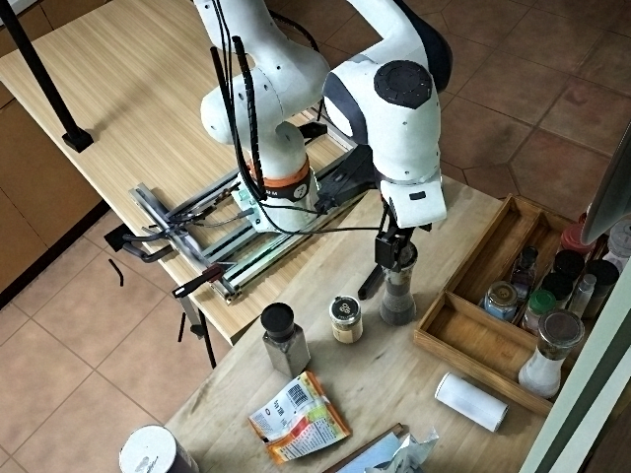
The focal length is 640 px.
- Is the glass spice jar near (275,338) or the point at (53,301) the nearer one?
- The glass spice jar near (275,338)
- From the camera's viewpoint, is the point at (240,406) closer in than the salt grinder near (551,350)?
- No
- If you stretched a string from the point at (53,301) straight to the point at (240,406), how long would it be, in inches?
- 61.0 in
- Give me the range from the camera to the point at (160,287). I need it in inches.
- 94.6 in
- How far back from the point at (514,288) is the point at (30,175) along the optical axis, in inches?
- 43.9 in
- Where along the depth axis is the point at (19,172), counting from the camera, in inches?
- 85.7 in
